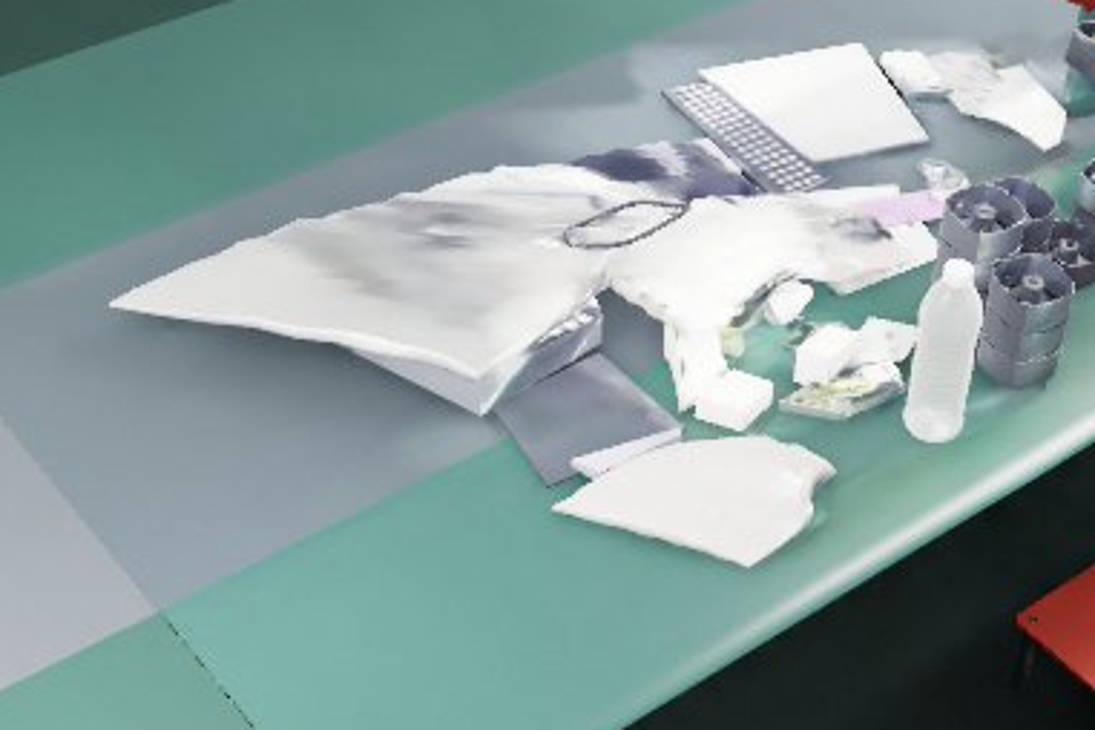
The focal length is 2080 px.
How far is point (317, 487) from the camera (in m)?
2.14
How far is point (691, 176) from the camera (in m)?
2.53
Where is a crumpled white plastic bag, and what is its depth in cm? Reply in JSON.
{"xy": [714, 277], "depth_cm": 232.6}
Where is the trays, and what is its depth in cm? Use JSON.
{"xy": [536, 366], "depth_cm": 226.6}
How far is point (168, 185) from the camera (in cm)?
248.0
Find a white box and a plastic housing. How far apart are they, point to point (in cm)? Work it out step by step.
White box: at (719, 406), depth ~ 224.5 cm
Plastic housing: at (995, 225), depth ~ 234.4 cm
Offset in the image plane ~ 36.5 cm
Depth offset = 234.4 - 224.5 = 9.9 cm
Distance = sqrt(offset in the image plane**2 + depth offset**2) = sqrt(36.5**2 + 9.9**2) = 37.8 cm
